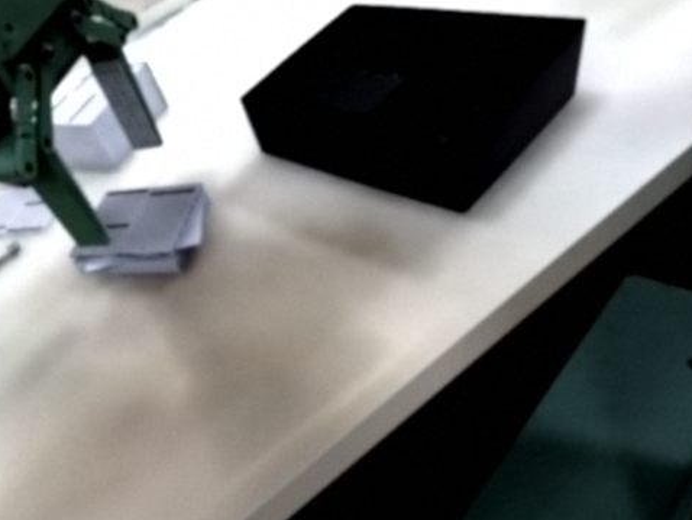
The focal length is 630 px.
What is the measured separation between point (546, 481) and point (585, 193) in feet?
1.383

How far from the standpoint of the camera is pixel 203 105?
527 millimetres

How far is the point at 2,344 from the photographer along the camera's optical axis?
0.370 meters

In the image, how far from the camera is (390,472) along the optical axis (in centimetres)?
106.1

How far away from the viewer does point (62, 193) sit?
1.055ft

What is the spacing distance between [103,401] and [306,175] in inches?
7.77

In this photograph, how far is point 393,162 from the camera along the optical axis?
1.207 feet

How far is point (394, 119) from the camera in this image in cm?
43.9

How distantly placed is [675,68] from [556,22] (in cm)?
7.5

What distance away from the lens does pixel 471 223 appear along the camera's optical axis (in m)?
0.362

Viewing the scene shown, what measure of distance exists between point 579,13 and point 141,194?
32.6cm

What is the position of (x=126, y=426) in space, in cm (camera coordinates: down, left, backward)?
(8.7, 11.5, -30.8)

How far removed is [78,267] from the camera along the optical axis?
39.7 centimetres

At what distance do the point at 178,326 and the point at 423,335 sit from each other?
0.445 ft

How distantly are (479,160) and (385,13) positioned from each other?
174mm

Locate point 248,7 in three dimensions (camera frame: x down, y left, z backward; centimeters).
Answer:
(-25.8, 10.6, -64.6)

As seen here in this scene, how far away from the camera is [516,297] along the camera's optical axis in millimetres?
328

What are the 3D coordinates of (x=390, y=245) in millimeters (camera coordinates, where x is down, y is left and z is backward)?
(-7, -20, -363)
